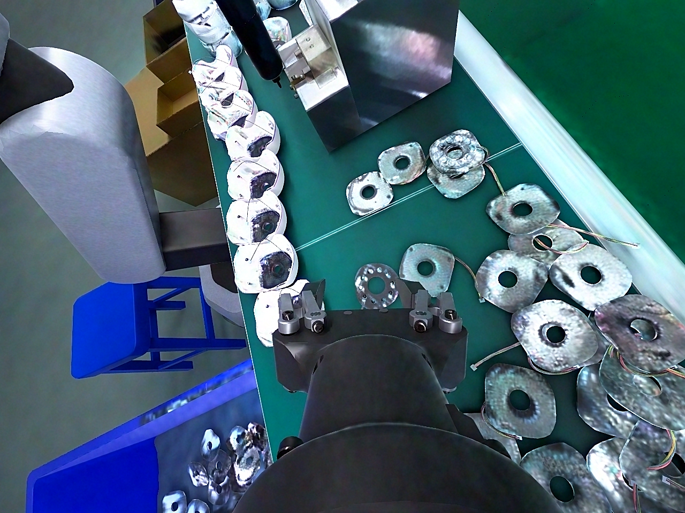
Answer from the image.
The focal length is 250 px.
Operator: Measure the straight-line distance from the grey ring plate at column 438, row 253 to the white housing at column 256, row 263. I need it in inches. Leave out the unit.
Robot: 9.6
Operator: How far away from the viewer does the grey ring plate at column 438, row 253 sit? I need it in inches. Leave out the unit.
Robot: 11.3
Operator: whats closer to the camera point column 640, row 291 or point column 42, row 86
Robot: point column 640, row 291
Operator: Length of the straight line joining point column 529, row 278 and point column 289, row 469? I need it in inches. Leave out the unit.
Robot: 11.3
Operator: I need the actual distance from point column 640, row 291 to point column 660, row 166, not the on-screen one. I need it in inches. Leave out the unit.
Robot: 5.2
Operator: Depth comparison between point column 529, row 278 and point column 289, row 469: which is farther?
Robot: point column 529, row 278
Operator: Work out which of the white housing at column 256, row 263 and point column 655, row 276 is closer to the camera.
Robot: point column 655, row 276
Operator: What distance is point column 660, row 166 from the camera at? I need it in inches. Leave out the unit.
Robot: 10.0
